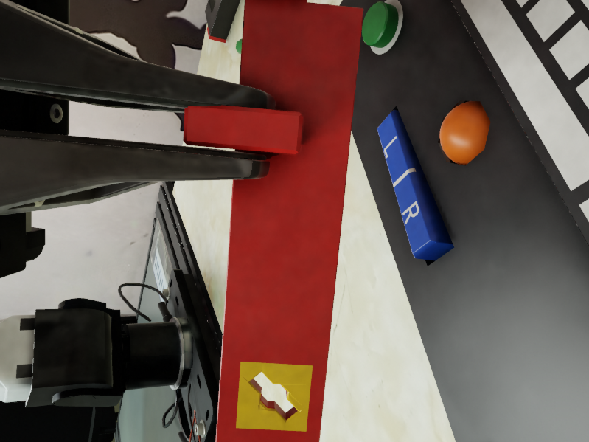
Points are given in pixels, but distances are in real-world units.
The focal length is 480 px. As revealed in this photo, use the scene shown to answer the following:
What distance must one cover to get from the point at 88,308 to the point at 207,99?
1.280ft

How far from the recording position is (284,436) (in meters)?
0.151

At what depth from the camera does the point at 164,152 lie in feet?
0.361

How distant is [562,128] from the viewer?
121 mm

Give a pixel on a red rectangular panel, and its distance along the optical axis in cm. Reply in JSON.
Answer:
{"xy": [300, 234], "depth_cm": 14.0}

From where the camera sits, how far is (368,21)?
0.648 feet

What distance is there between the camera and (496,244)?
14.4cm

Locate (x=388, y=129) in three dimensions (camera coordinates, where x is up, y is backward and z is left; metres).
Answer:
(0.036, -0.188, -0.037)

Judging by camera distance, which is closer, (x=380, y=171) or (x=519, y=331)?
(x=519, y=331)

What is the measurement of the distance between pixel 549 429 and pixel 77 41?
15.0 centimetres

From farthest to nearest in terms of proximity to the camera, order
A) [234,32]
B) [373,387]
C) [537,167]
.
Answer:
[234,32] > [373,387] > [537,167]

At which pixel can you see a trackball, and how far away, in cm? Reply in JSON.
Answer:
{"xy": [466, 142], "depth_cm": 15.2}

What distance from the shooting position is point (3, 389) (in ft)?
1.240

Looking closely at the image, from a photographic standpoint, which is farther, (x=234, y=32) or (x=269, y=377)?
(x=234, y=32)

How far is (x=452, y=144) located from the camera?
155 mm

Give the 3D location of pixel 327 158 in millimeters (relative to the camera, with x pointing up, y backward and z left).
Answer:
(18, -137, -9)

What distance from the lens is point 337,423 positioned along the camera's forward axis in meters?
0.285

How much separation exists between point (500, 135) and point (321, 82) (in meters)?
0.057

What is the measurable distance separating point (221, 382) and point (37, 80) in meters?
0.097
